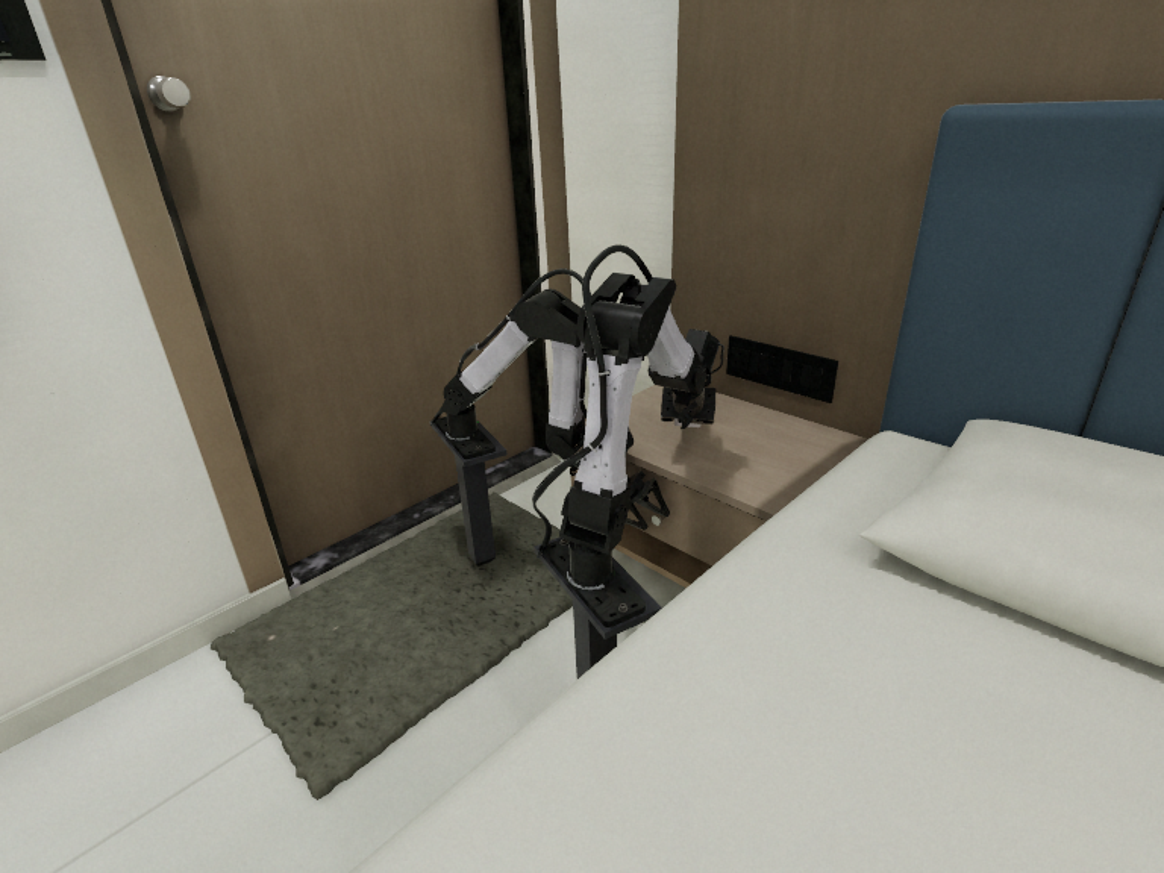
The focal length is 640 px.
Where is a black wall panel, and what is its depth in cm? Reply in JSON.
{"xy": [788, 375], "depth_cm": 140.7}
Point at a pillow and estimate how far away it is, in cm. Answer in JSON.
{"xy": [1054, 540], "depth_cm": 74.0}
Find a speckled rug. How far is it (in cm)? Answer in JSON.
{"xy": [446, 631], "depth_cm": 135.2}
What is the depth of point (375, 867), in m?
0.537
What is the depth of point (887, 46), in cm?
107.1
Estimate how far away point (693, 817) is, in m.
0.562
